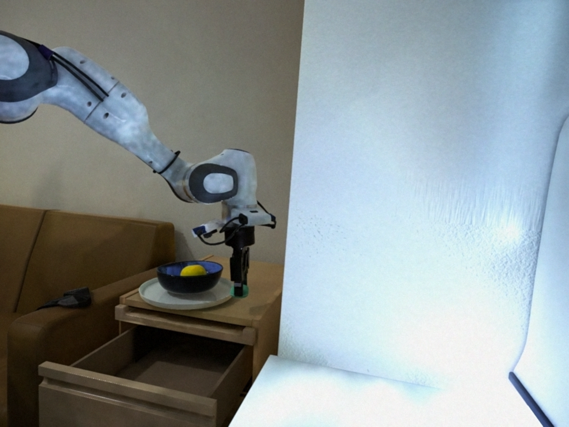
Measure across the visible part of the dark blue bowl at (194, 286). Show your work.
Actual size: about 16.7 cm
Opposite edges: (157, 277), (220, 277)
Size in the image = 220 - 157 = 63 px
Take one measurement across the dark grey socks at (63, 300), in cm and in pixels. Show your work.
Actual size: about 12.7 cm
Opposite edges: (44, 304), (90, 296)
Size in the image = sqrt((90 - 44)^2 + (304 - 296)^2) = 47 px
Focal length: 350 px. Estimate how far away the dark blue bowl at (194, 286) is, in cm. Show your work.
Distance from the camera = focal length * actual size / size in the image = 350 * 16.7 / 63 = 92.8 cm
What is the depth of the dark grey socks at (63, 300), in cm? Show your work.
Distance from the camera = focal length * actual size / size in the image = 350 * 12.7 / 47 = 94.6 cm
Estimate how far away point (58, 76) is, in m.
0.570
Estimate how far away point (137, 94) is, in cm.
151.5
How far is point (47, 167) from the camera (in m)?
1.660
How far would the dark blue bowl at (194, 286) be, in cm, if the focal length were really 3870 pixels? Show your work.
Distance from the camera = focal length * actual size / size in the image = 3870 * 16.7 / 63 = 1025.9 cm
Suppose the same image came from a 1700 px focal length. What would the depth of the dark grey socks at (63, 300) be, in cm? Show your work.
Distance from the camera = focal length * actual size / size in the image = 1700 * 12.7 / 47 = 459.4 cm
